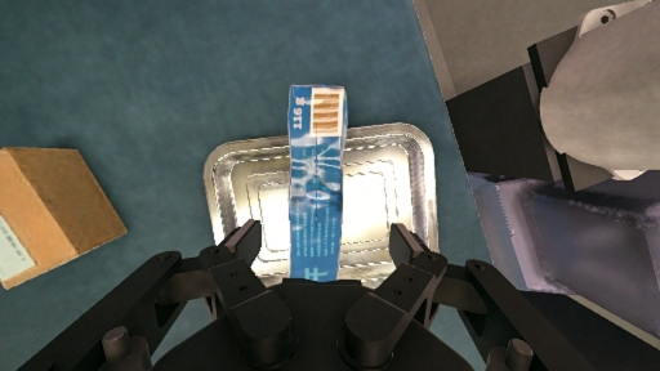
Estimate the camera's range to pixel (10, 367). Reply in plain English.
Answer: Measured from the camera, pixel (10, 367) is 29.2 centimeters away.
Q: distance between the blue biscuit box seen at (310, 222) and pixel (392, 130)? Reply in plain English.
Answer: distance from the blue biscuit box seen at (310, 222) to pixel (392, 130) is roughly 12.7 centimeters
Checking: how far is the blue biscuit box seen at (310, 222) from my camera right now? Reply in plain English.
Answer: By my estimate, the blue biscuit box seen at (310, 222) is 20.5 centimeters from the camera.
